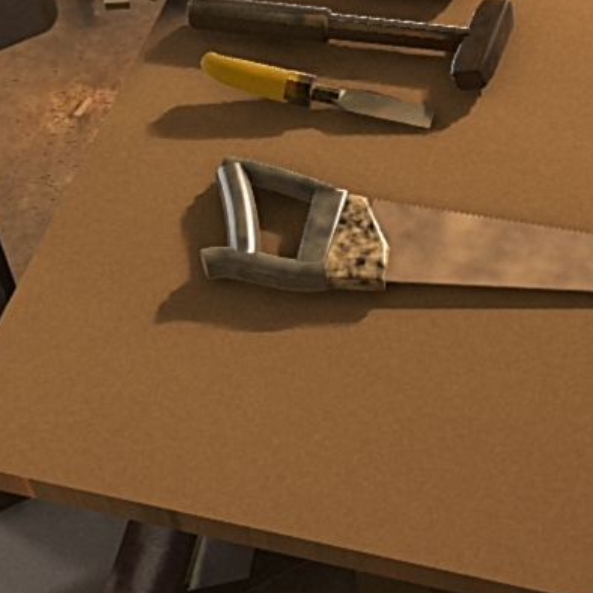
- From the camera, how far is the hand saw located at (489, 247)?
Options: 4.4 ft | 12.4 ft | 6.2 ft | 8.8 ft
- 4.4 ft
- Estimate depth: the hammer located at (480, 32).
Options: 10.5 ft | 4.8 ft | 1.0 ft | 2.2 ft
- 4.8 ft
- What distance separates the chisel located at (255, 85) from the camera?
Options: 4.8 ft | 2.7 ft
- 4.8 ft
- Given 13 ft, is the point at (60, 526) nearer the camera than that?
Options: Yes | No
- Yes
